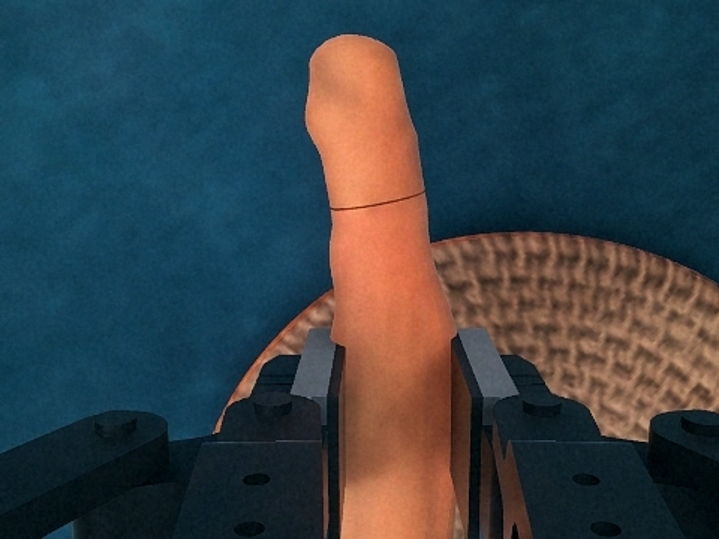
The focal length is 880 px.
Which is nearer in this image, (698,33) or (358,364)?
(358,364)

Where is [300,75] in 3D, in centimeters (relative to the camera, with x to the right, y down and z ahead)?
(-1.3, -4.2, 19.2)

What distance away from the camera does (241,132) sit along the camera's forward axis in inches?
7.66

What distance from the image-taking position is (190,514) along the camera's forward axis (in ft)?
0.24

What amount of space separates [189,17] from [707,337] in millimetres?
134

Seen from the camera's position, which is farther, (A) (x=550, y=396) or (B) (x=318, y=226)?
(B) (x=318, y=226)

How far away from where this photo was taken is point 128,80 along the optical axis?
19.3 cm

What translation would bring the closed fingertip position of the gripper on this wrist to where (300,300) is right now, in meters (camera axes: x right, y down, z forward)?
(-0.020, -0.014, 0.053)

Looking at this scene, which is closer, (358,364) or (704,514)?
(704,514)

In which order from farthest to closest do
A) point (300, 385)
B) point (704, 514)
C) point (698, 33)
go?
point (698, 33) → point (300, 385) → point (704, 514)

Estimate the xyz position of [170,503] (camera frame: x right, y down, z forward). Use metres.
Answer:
(-0.022, 0.027, 0.102)

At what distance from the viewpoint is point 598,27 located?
18.9 cm

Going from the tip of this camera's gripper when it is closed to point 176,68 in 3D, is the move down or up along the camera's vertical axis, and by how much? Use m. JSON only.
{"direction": "up", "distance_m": 0.065}

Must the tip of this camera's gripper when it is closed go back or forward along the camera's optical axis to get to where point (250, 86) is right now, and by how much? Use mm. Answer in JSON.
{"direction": "forward", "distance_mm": 44}

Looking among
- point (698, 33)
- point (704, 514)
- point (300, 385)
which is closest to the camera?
point (704, 514)

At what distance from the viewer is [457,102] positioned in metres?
0.19

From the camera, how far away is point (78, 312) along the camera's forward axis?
0.666ft

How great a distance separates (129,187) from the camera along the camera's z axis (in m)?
0.20

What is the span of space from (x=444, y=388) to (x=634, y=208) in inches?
3.13

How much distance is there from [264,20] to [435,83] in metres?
0.04

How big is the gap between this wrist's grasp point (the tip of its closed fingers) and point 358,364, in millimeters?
14

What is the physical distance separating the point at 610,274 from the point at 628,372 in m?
0.02

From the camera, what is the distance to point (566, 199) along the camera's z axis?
0.20m

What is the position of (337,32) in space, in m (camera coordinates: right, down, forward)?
(-0.005, -0.051, 0.190)

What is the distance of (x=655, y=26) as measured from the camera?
0.620ft

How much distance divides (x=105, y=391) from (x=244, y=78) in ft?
0.26

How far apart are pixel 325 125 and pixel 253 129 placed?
0.06 meters
